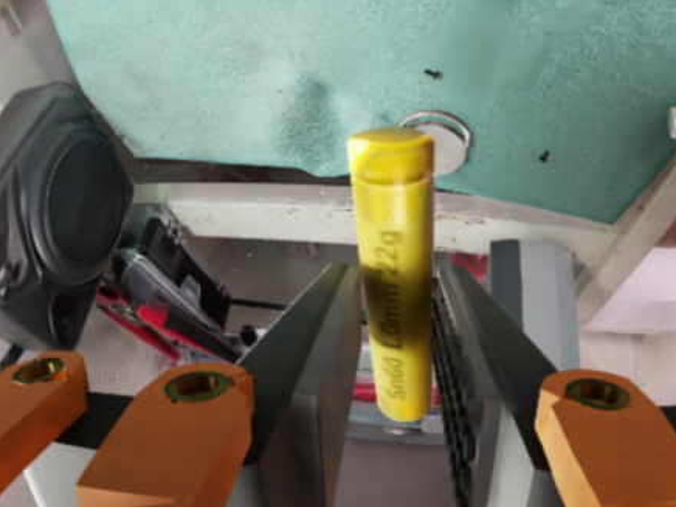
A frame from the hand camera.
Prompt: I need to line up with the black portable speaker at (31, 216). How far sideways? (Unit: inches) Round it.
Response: For the black portable speaker at (31, 216): 7 in left.

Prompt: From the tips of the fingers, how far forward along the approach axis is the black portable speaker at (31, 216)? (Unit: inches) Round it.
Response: That'd be 3 in.

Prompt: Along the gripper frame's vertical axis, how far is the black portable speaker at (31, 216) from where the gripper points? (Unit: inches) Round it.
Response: The gripper's vertical error to the black portable speaker at (31, 216), expressed in its own frame, is 1 in up.

